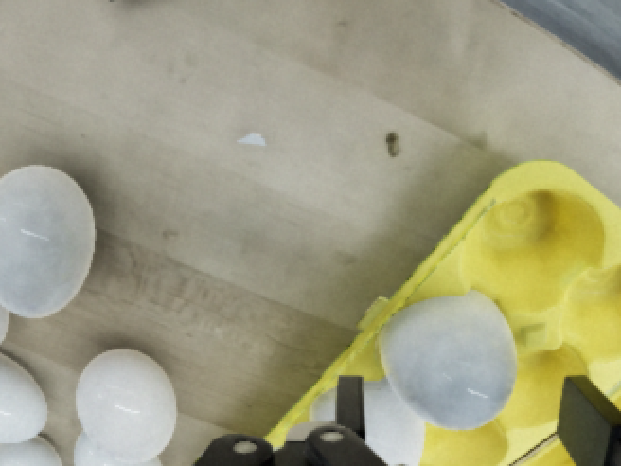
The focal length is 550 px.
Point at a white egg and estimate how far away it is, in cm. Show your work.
Pixel: (459, 338)
Opposite edges: (430, 299), (473, 427)
Span in pixels = √((473 - 430)² + (427 - 299)²) = 135 px
Physical span ≈ 4.2 cm
Distance = focal length · physical span / span in pixels = 550 · 4.2 / 135 = 17.1 cm
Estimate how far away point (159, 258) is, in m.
0.20
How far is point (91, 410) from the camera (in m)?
0.20
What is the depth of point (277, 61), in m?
0.16
